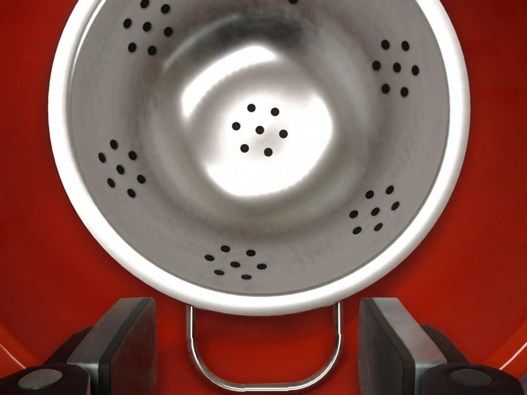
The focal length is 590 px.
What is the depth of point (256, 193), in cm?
17.1
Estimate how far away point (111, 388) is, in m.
0.086
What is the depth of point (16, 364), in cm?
12.2
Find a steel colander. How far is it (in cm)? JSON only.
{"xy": [310, 132], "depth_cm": 17.3}
